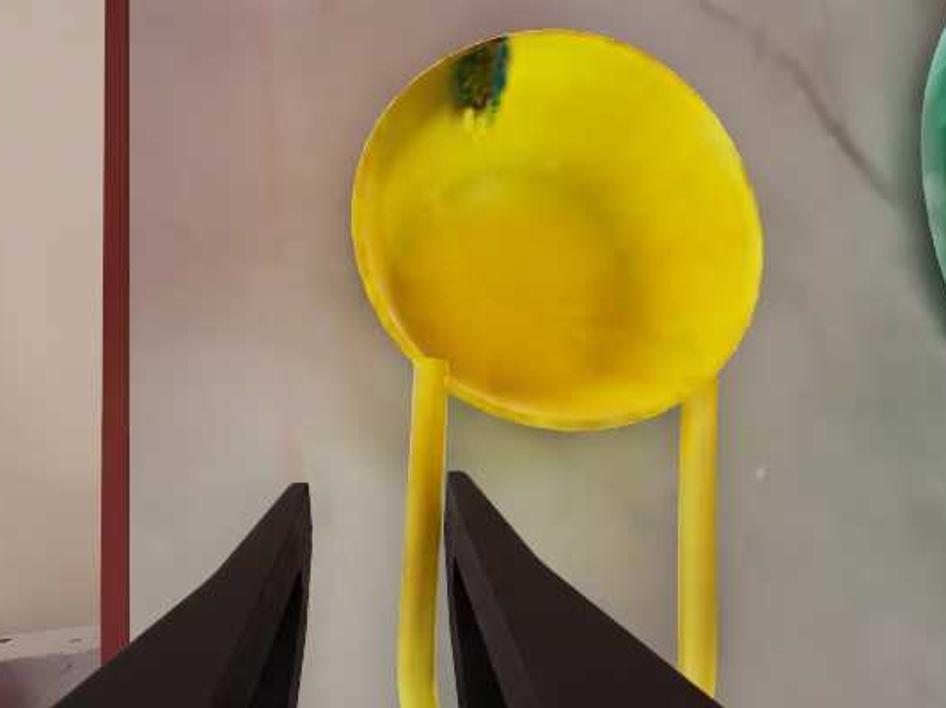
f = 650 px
the yellow measuring cup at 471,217 camera distance: 16.9 centimetres
the spot at 380,173 relative to gripper: Right: 0.1 centimetres / up: 4.5 centimetres / forward: 5.3 centimetres
the yellow measuring cup lateral displacement relative to the gripper: Right: 2.4 centimetres
the spot at 471,332 lateral side relative to the gripper: Right
tool tip to the spot at 707,424: 6.3 centimetres
the spot at 471,332 distance along gripper axis: 5.6 centimetres
